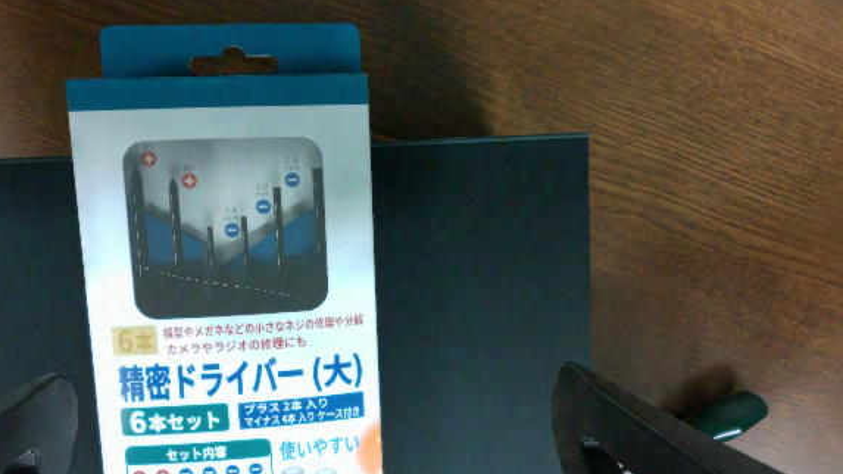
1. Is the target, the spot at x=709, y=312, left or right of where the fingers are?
Right
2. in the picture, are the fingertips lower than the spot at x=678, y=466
No
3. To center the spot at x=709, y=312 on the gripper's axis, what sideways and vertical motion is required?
0.204 m right, then 0.072 m down
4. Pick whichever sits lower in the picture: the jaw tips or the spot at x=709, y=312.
The jaw tips
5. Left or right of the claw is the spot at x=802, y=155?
Right
